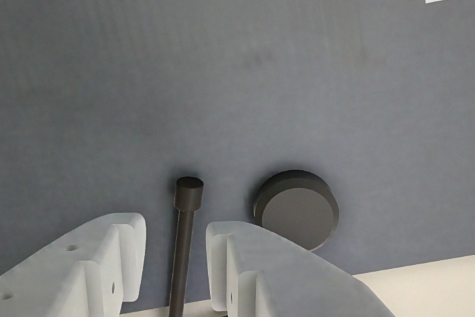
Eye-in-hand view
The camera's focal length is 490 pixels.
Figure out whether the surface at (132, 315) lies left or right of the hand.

Left, no doubt.

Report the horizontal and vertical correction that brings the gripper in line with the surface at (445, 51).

Jog 0.036 m right and 0.023 m up.

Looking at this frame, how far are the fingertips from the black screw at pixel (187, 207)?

It's 0.018 m.

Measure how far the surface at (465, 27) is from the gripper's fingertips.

About 0.052 m.

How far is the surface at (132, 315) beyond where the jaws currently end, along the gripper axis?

Around 0.023 m forward.

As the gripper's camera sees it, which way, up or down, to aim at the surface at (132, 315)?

Looks like down.

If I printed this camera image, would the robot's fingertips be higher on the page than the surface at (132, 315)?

Yes.

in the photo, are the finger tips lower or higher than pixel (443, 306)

The finger tips are higher in the photo.

